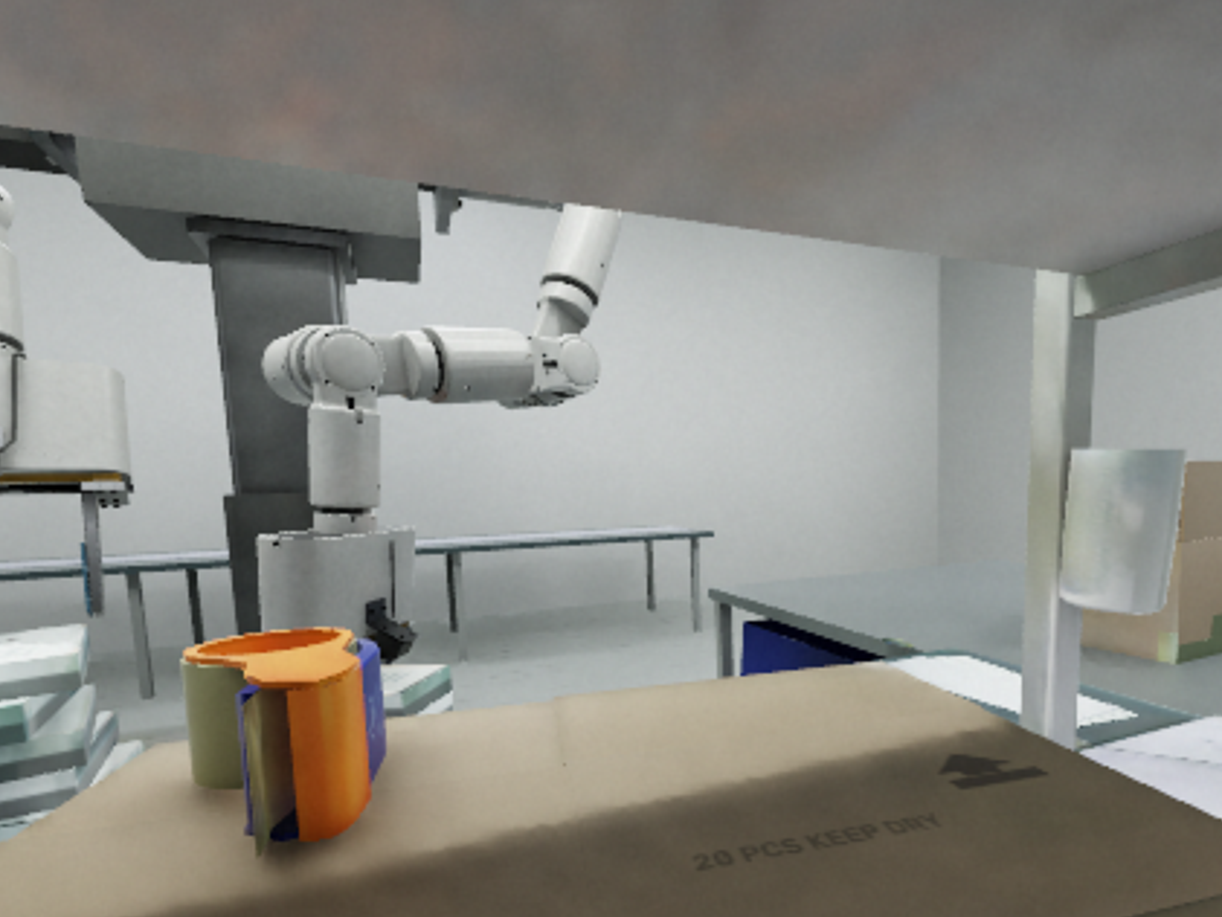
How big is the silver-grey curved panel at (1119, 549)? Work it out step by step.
Actual span: about 12.0 cm
Opposite edges: (1113, 612), (1129, 450)
Apparent span = sqrt((1129 - 1113)^2 + (612 - 450)^2) = 163 px
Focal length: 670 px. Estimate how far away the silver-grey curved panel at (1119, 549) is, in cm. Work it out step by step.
Depth = focal length * actual span / apparent span = 670 * 12.0 / 163 = 49.3 cm
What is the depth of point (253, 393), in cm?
73.9
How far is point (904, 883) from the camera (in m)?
0.218
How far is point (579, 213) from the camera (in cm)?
81.2
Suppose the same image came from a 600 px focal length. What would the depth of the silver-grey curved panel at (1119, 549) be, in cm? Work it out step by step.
Depth = focal length * actual span / apparent span = 600 * 12.0 / 163 = 44.2 cm
